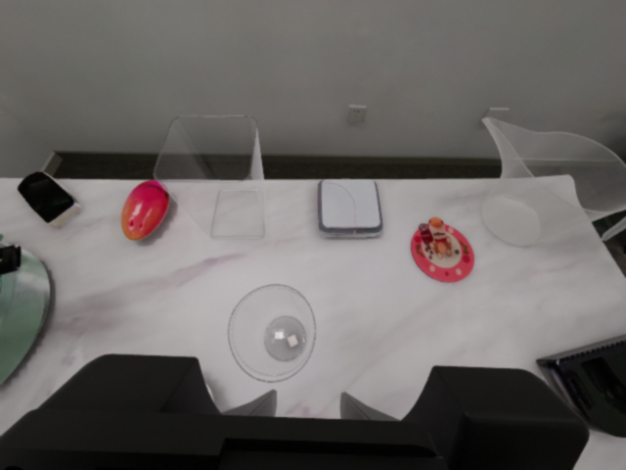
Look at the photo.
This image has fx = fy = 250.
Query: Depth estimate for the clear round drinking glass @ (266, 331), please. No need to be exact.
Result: About 15 inches.
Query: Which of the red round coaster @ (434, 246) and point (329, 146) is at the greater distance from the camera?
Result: Point (329, 146), I'd say.
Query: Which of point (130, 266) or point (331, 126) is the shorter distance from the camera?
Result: The nearer one is point (130, 266).
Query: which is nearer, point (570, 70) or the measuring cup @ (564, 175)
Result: Should be the measuring cup @ (564, 175).
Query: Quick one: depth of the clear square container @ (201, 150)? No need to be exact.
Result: I'd say 16 inches.
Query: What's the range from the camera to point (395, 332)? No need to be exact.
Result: Maybe 15 inches.
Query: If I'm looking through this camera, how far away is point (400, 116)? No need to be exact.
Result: It's roughly 47 inches from the lens.
